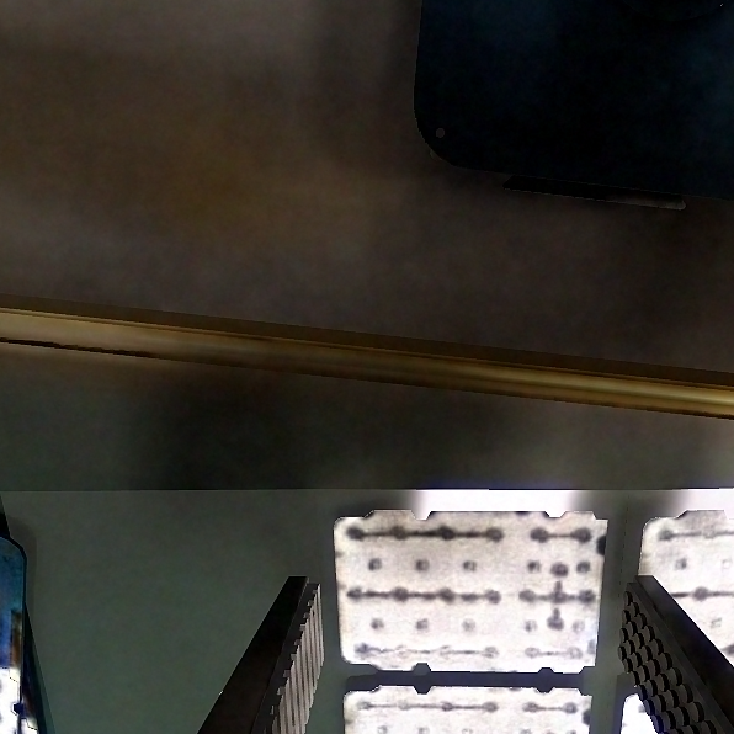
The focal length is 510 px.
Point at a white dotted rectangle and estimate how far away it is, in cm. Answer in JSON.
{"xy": [483, 585], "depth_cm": 13.5}
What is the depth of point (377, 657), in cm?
14.2
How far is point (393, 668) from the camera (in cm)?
14.2
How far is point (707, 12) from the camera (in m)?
0.56
